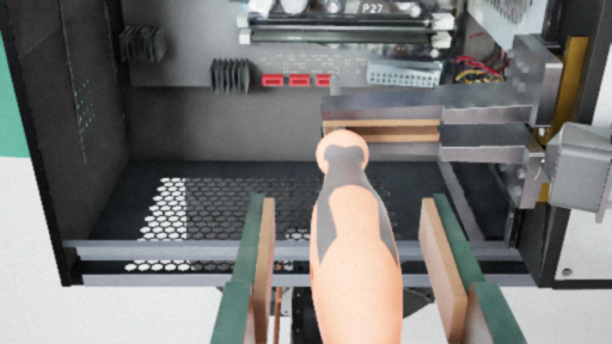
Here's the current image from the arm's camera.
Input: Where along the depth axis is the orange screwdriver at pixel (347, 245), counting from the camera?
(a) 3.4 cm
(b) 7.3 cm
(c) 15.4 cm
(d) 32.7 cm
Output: (c)
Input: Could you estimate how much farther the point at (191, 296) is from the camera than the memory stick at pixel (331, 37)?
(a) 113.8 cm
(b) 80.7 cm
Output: (a)
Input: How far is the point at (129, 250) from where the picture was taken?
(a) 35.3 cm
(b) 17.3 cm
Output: (a)
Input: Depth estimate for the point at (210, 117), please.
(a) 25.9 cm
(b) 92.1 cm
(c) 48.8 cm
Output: (c)
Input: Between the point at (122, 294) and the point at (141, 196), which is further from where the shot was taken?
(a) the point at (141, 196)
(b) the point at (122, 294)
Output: (b)
